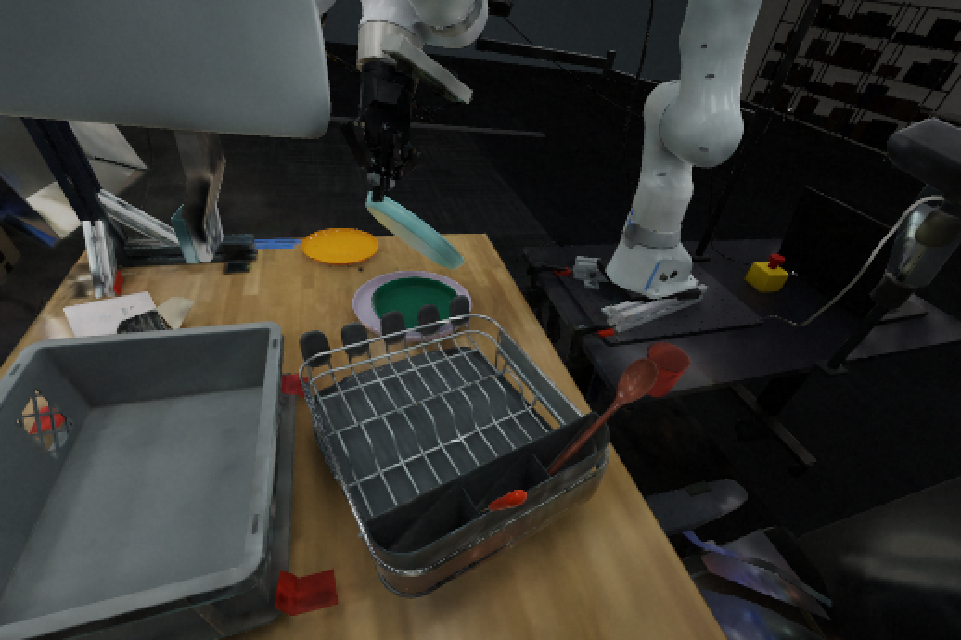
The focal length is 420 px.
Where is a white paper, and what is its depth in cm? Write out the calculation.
Pixel: (104, 320)
Opposite edges: (67, 319), (190, 307)
Span in the image = √((190 − 67)² + (319 − 307)²) = 124 px
Actual span ≈ 20.6 cm
Distance from the camera = focal length × actual span / span in the image = 420 × 20.6 / 124 = 69.8 cm
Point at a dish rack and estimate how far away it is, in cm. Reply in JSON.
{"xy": [477, 410], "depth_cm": 69.5}
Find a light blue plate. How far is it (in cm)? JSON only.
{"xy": [401, 225], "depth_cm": 63.8}
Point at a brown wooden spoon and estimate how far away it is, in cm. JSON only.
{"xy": [640, 371], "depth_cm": 54.4}
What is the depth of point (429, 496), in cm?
44.7
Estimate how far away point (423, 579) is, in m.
0.428
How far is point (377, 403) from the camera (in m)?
0.685
